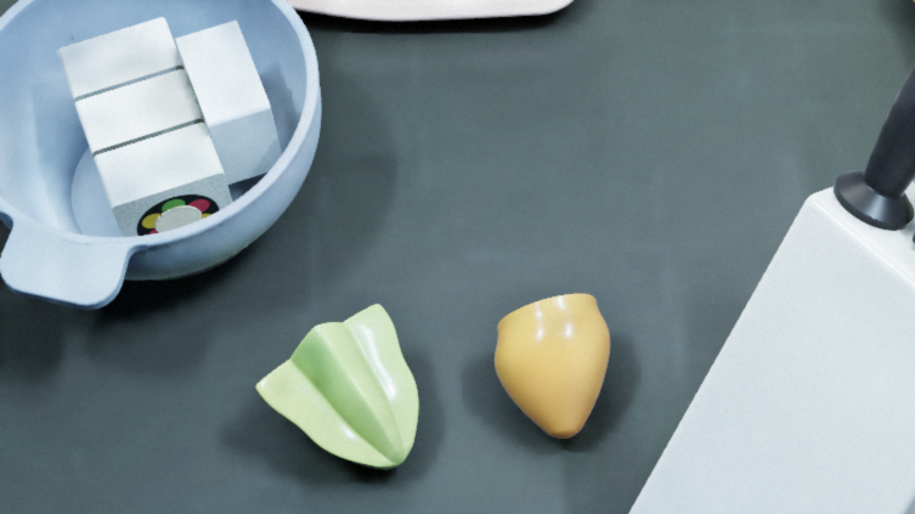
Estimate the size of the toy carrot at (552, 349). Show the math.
Real span ≈ 4.5 cm
Edge pixels: (552, 298), (552, 436)
Span in pixels = 436 − 298 = 138 px
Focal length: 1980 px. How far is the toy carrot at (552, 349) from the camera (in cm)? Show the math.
Depth = focal length × real span / span in pixels = 1980 × 4.5 / 138 = 64.6 cm
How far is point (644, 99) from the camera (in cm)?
71.3
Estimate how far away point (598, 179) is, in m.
0.70
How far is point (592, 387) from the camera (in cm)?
63.4
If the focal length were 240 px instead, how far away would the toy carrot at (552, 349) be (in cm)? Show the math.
Depth = focal length × real span / span in pixels = 240 × 4.5 / 138 = 7.8 cm
